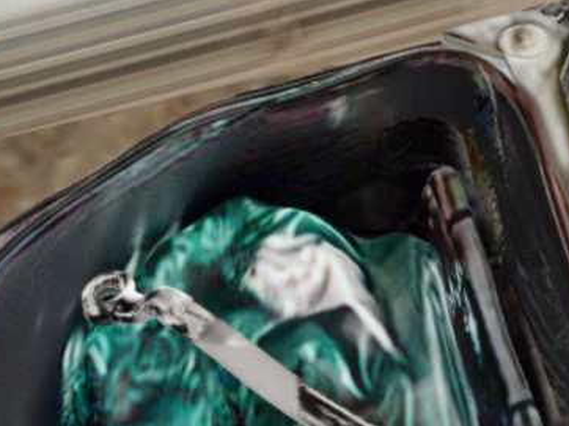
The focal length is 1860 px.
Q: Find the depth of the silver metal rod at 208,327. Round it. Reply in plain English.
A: Roughly 67 cm from the viewpoint.
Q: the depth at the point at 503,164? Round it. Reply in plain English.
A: 69 cm or so.
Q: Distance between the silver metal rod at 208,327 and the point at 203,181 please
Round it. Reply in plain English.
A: Just about 8 cm.
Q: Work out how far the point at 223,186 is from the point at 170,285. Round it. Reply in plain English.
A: The distance is about 4 cm.
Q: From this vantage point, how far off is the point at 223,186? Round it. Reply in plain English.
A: I'd estimate 73 cm.
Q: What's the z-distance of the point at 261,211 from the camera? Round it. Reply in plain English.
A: Close to 71 cm.
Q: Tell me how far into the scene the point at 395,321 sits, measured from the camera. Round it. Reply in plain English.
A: Around 67 cm.
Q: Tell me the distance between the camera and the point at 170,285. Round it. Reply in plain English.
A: Around 73 cm.
